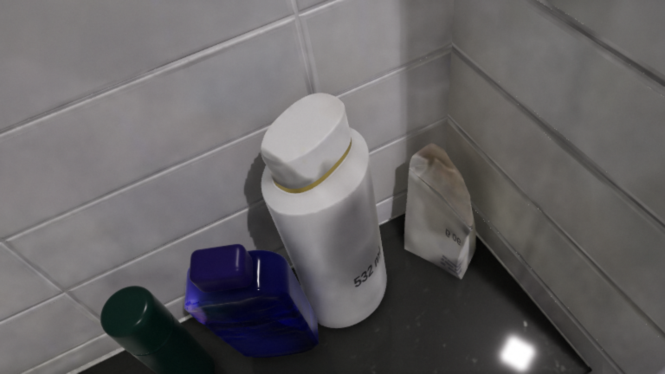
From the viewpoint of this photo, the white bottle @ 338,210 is 0.319 metres away.
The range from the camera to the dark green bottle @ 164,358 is 0.370 metres.
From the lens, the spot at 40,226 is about 0.333 metres away.
